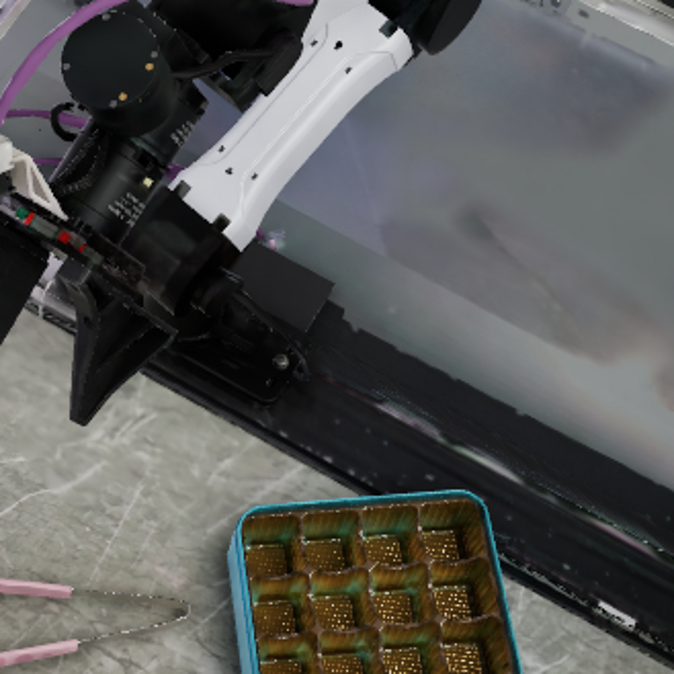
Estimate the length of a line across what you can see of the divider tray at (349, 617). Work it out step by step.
Actual size ≈ 17.6 cm
Edge pixels: (254, 640), (503, 612)
Size in pixels = √((503 - 254)² + (640 - 612)²) = 251 px
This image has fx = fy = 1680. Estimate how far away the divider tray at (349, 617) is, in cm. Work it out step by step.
Distance = focal length · actual size / size in pixels = 1680 · 17.6 / 251 = 117.8 cm
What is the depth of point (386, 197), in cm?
140.9
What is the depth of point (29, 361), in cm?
130.9
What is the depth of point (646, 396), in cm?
132.6
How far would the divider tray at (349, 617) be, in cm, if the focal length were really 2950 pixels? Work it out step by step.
Distance = focal length · actual size / size in pixels = 2950 · 17.6 / 251 = 206.9 cm
